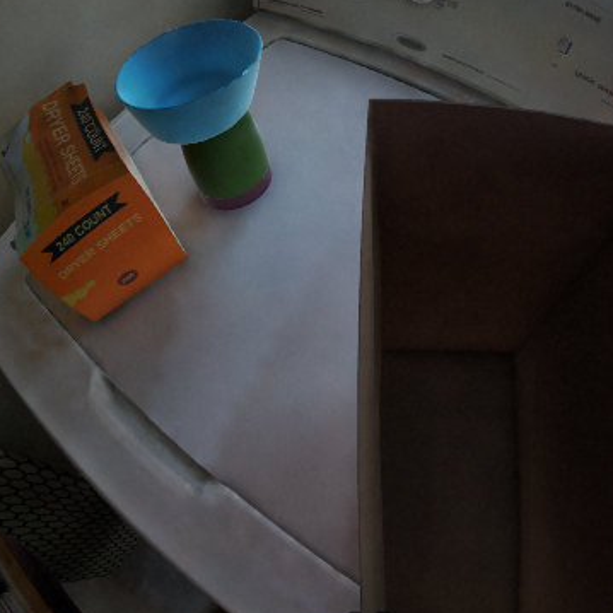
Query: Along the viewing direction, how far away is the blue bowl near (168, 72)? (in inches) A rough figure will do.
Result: Somewhere near 15 inches.
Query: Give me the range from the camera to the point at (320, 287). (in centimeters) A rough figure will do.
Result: Maybe 39 centimeters.
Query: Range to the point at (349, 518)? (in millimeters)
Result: Estimated at 311 millimeters.
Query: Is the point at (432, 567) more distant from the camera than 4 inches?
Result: yes
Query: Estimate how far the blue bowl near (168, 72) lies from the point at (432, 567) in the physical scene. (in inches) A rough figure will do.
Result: The distance is about 17 inches.
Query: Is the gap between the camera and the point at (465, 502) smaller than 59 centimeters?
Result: yes
